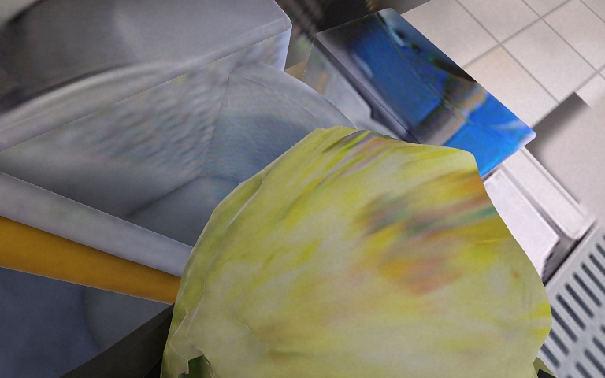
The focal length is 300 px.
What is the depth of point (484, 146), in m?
0.43
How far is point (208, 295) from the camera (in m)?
0.07
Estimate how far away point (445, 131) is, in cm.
42.8
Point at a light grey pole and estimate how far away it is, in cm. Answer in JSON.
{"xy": [128, 235], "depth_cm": 21.4}
